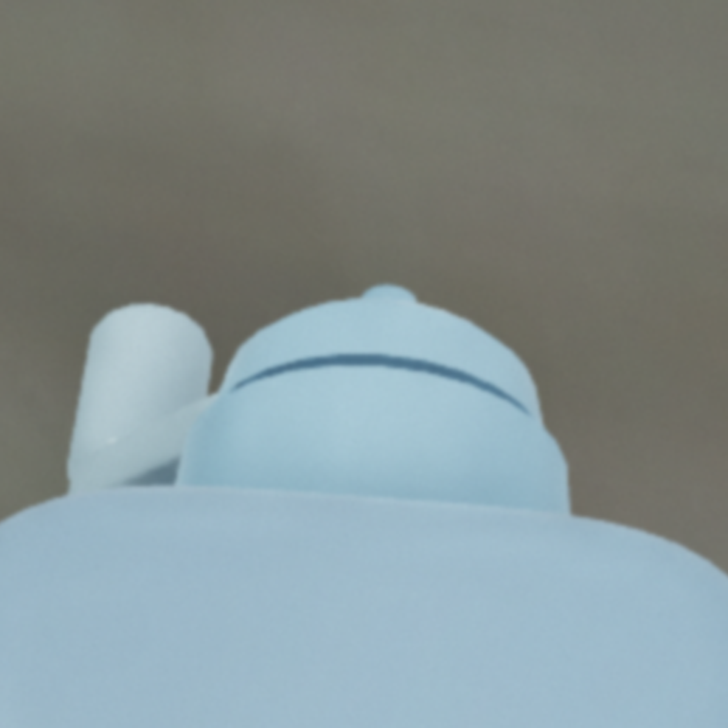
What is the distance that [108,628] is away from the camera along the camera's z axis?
10.2 centimetres

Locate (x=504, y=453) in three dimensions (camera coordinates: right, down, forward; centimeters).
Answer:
(1.0, 0.6, 12.6)

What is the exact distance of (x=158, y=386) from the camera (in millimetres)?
156

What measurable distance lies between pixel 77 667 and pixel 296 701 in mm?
12

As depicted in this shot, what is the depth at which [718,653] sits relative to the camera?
4.06 inches

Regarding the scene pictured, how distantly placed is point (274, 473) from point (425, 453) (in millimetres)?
10

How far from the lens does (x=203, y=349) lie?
161mm

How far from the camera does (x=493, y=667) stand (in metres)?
0.10

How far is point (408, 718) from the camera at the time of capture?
9.9 cm

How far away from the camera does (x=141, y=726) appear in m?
0.10

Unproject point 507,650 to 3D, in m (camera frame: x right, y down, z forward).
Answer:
(0.008, 0.016, 0.102)

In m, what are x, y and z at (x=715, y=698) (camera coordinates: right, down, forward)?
(0.019, 0.019, 0.101)

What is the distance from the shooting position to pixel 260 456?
4.90 inches

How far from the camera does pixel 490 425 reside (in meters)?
0.13
